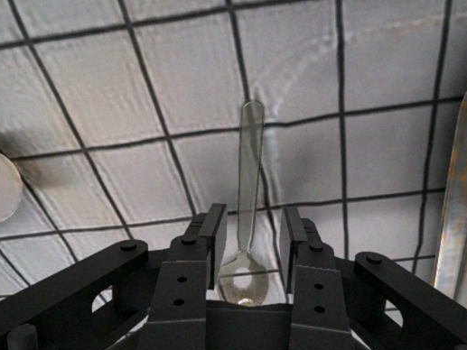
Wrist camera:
Could you tell me how far to the left or right the spot at (409, 161) is from the fingers? Roughly is fine.

right: 7 cm

Could you tell me how far to the left or right the spot at (364, 241) is from the fingers? Roughly is fine.

right: 6 cm

Could you tell me how far to the left or right the spot at (187, 190) is from the fingers? Roughly is fine.

left: 3 cm

How much distance separates the camera from the spot at (409, 161)? Roughly is fine.

about 15 cm

Up-down offset from the TCP line to the spot at (364, 241), per the wrist camera? Roughly is fine.

down: 2 cm

